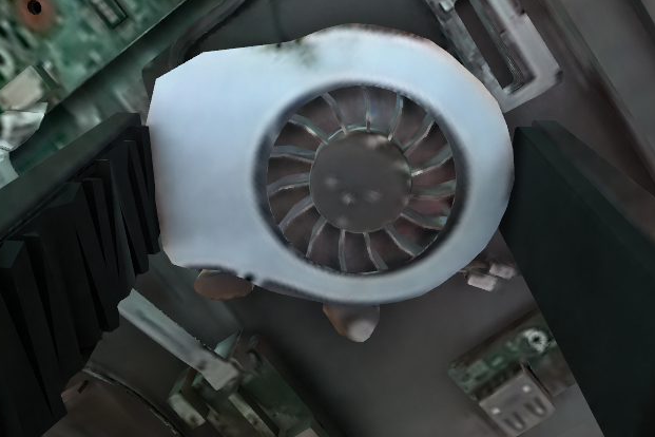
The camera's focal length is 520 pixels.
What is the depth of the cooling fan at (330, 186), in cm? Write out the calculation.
Physical span ≈ 5.8 cm
Edge pixels: (159, 221), (512, 151)
Span in the image = √((512 - 159)² + (221 - 151)²) = 360 px
Depth = focal length · physical span / span in the image = 520 · 5.8 / 360 = 8.4 cm
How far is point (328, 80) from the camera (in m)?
0.079
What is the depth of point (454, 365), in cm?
12.3
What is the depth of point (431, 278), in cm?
8.9
